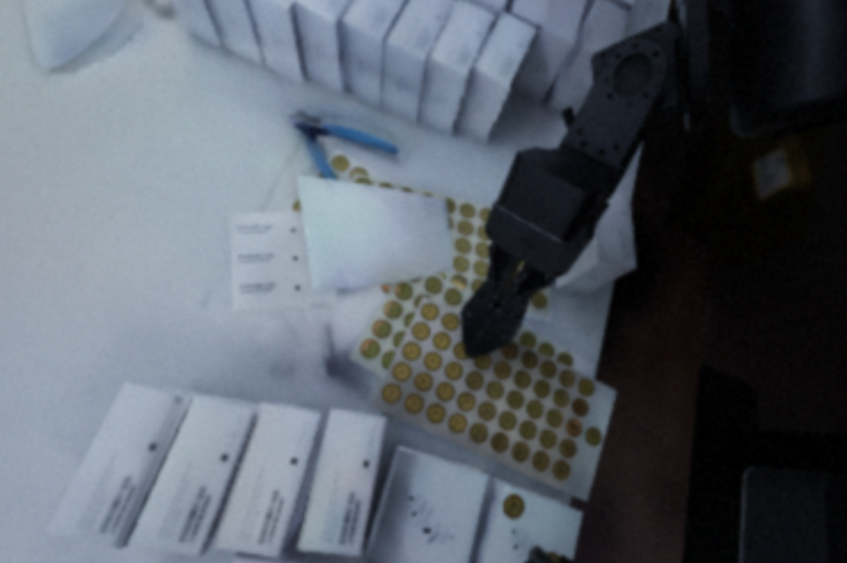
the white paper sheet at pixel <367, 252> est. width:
167 mm
